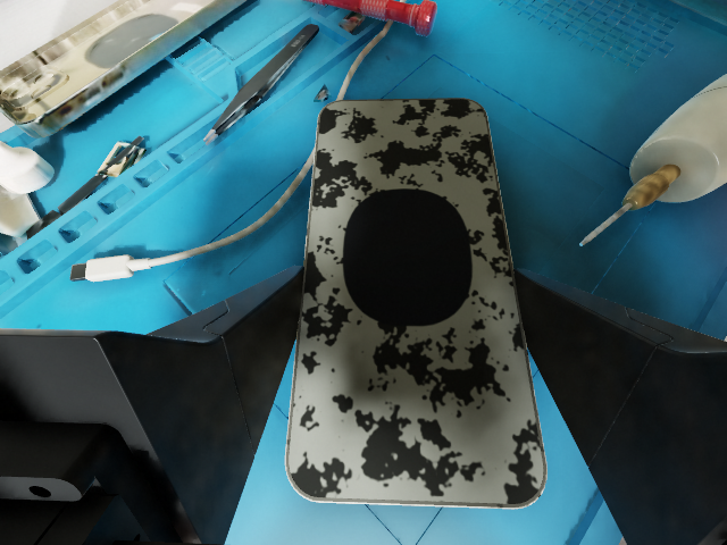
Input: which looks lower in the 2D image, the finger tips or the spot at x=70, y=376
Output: The spot at x=70, y=376
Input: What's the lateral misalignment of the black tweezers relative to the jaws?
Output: Left by 2.4 in
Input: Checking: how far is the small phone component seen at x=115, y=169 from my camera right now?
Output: Approximately 5.7 in
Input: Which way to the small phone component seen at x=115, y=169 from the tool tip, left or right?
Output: Left
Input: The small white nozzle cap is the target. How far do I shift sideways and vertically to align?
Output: Left by 6.6 in, up by 1.1 in
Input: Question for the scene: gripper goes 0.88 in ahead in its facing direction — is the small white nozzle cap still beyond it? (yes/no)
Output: Yes
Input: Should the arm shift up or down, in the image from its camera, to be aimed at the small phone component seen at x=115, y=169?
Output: Up
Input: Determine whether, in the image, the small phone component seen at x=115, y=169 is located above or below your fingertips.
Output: Above
